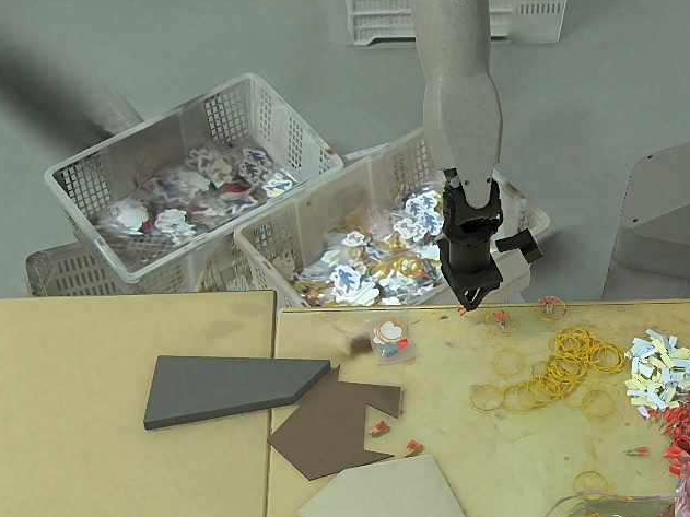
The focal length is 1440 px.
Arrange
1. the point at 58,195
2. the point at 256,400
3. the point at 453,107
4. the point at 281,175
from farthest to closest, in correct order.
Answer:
the point at 281,175 → the point at 58,195 → the point at 256,400 → the point at 453,107

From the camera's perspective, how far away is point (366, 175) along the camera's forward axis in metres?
2.74

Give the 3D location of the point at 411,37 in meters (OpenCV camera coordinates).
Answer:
(0.170, -0.564, 3.669)

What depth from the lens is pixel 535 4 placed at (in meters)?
3.58

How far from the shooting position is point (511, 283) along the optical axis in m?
2.67

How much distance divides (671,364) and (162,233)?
1151 mm

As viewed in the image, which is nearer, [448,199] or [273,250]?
[448,199]

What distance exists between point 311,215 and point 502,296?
390 mm

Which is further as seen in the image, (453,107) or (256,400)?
(256,400)

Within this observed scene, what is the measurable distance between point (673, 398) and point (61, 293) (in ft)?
4.51

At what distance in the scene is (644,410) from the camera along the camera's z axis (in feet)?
6.58

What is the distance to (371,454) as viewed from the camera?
6.496 feet

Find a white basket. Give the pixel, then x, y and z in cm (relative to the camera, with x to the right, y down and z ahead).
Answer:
[377, 174], at (6.3, -16.1, 275.2)

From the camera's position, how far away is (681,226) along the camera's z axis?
107.41 inches

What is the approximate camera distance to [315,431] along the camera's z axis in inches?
79.17

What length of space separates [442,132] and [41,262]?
1198mm

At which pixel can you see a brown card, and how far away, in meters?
[320, 436], 2.004 meters

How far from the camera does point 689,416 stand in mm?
1984

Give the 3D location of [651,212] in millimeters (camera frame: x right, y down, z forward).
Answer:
(587, -88, 2749)
